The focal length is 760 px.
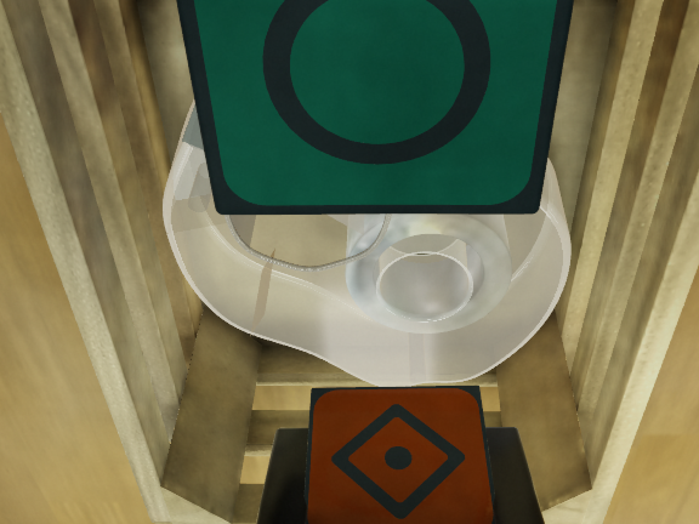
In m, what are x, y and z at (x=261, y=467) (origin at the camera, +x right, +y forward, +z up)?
(-0.031, 0.275, -0.074)

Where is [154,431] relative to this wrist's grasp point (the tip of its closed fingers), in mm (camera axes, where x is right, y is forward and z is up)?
(-52, 34, 0)

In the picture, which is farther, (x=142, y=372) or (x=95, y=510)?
(x=95, y=510)

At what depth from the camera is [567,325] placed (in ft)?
0.663

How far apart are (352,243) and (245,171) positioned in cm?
5.7

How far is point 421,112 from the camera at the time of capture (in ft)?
0.371

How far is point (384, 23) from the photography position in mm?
104

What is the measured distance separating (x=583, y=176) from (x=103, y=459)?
0.193m

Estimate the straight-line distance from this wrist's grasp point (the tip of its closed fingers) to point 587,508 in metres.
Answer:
0.066

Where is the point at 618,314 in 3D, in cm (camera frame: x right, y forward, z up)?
(5.9, 16.6, -1.2)

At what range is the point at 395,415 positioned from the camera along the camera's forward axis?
0.417 ft

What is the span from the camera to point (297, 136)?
11.7cm

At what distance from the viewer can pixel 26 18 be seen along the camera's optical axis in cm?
10.9

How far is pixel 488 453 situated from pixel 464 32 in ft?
0.212

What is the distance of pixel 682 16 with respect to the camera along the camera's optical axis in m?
0.122

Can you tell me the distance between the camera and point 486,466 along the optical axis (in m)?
0.119

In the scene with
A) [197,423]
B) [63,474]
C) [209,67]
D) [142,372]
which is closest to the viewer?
[209,67]

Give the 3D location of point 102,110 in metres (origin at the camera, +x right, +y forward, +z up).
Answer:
(-0.045, 0.140, 0.027)

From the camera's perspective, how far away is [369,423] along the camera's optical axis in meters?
0.126

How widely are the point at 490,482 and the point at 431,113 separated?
5.7 centimetres

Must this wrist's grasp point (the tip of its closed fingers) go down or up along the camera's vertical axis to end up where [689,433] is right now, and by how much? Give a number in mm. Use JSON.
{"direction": "down", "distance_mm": 21}

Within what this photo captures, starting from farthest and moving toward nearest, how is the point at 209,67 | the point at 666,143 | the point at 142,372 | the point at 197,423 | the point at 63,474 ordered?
the point at 63,474, the point at 197,423, the point at 142,372, the point at 666,143, the point at 209,67

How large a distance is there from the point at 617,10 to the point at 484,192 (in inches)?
2.41

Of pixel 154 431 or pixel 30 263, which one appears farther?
pixel 30 263

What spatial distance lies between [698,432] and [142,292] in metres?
0.192

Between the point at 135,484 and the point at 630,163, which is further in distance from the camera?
the point at 135,484

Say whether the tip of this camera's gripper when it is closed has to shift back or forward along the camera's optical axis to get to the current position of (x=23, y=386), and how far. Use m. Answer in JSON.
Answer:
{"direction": "forward", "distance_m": 0.111}
